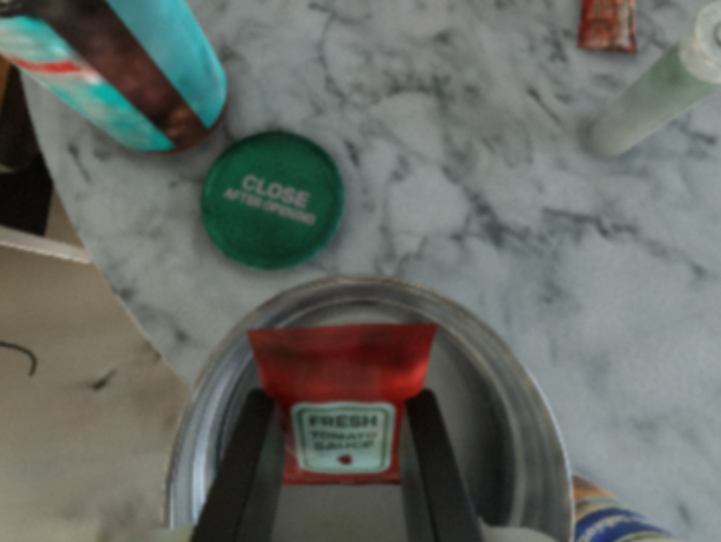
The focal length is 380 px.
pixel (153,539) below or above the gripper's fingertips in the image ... below
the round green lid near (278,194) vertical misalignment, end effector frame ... up by 1.8 cm
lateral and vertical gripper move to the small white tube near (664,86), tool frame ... right by 15.0 cm / up by 7.6 cm
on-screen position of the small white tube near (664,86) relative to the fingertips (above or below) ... above
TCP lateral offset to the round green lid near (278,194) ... left by 4.1 cm
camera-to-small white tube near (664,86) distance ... 17.7 cm
